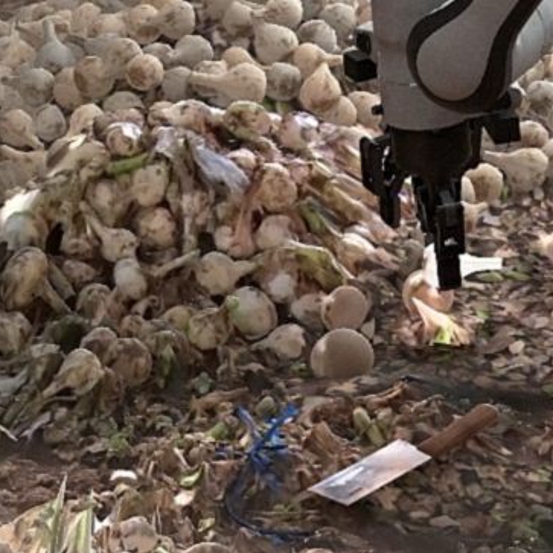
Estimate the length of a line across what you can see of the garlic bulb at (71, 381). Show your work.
True size ≈ 5.9 cm
Opposite edges: (58, 399), (92, 353)
Size in the image = sqrt((92 - 58)^2 + (399 - 353)^2) = 57 px
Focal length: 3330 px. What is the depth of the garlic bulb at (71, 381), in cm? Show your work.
Distance from the camera = focal length * true size / size in the image = 3330 * 5.9 / 57 = 344.7 cm
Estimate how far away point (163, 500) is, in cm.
325.2
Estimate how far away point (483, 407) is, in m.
3.386
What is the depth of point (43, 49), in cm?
384.6
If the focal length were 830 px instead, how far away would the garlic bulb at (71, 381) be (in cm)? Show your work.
Distance from the camera = focal length * true size / size in the image = 830 * 5.9 / 57 = 85.9 cm
